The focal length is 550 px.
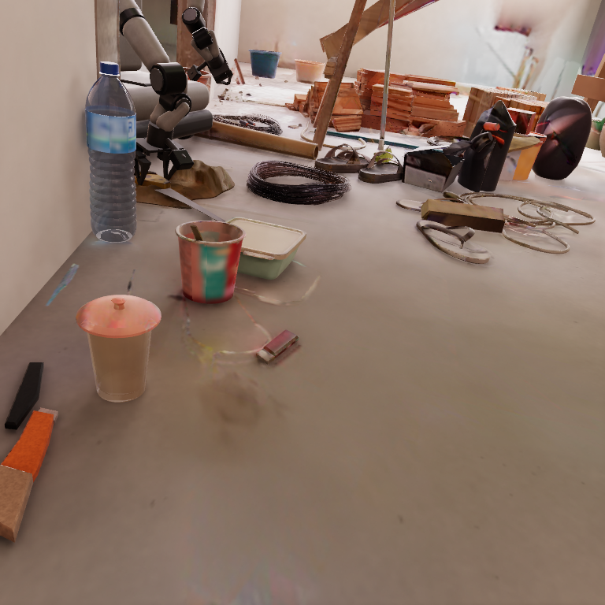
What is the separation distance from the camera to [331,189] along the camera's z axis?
1445 mm

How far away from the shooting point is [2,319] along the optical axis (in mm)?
719

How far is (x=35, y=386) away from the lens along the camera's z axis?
624 millimetres

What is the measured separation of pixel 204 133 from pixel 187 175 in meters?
0.633

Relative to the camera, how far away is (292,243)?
1005 mm

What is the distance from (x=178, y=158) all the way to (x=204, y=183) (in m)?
0.158

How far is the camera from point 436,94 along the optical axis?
2.742 m

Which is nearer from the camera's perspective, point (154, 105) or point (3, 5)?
point (3, 5)

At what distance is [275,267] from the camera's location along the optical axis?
0.961 m

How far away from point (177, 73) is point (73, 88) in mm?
338

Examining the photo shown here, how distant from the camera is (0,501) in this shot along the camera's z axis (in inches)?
18.64

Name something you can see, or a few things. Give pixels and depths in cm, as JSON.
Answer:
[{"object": "clear water bottle", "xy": [119, 139], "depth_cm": 95.0}, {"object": "black bar", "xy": [18, 413], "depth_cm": 58.2}, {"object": "orange scraper", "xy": [31, 454], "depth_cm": 53.1}, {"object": "bamboo stick", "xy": [297, 150], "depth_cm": 188.3}]

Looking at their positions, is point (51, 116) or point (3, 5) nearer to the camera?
point (3, 5)

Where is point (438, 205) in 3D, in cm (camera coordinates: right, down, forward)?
(35.1, -25.1, 141.3)

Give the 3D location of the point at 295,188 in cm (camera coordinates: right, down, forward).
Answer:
(-1.7, -29.3, 140.6)

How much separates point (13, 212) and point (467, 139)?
2327mm

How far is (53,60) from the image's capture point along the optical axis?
799 mm

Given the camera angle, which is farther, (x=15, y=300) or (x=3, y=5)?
(x=15, y=300)
